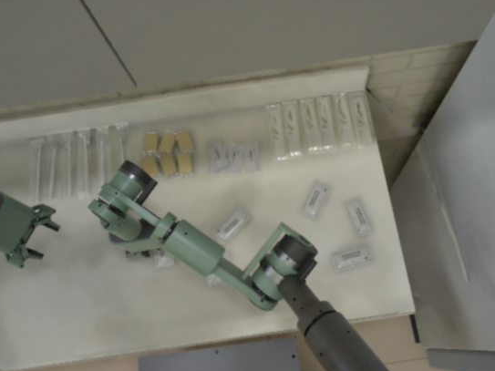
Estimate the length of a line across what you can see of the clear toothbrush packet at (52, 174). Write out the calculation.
Real size ≈ 20.7 cm
Opposite edges: (52, 205), (53, 131)
Size in the image = sqrt((53 - 52)^2 + (205 - 131)^2) = 74 px
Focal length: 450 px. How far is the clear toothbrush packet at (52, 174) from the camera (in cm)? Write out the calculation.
Distance from the camera = focal length * real size / size in the image = 450 * 20.7 / 74 = 125.9 cm
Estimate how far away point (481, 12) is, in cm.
48.2
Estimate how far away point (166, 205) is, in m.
1.141
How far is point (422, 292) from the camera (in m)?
1.640
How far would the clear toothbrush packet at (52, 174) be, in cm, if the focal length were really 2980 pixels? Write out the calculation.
Distance from the camera = focal length * real size / size in the image = 2980 * 20.7 / 74 = 833.6 cm
